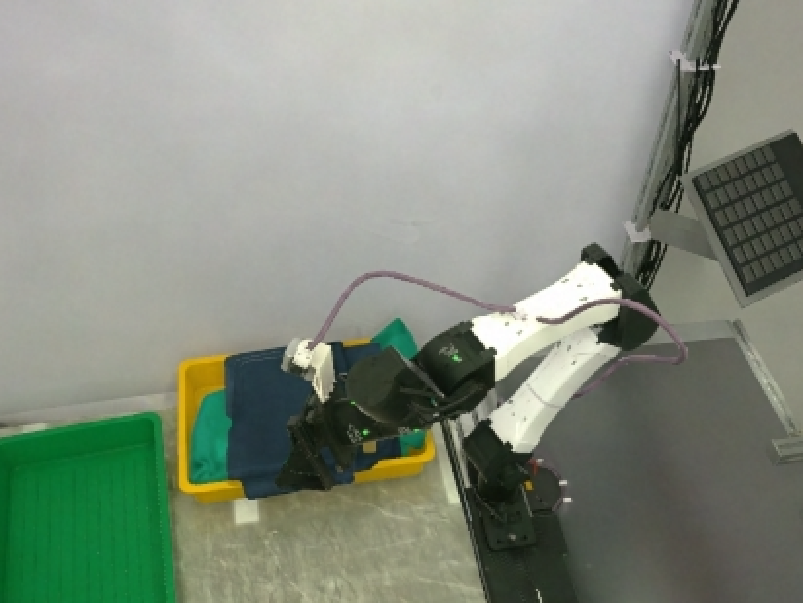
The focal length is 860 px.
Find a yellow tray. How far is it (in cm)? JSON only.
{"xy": [199, 373], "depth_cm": 139.7}
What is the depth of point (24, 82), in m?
1.000
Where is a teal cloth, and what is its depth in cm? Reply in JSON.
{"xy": [217, 422], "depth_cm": 130.4}
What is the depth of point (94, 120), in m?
1.051
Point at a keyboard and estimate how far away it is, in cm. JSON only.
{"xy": [757, 200], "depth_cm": 119.2}
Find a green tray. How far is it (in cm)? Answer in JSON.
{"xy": [55, 555], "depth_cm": 123.0}
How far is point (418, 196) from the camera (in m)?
1.233
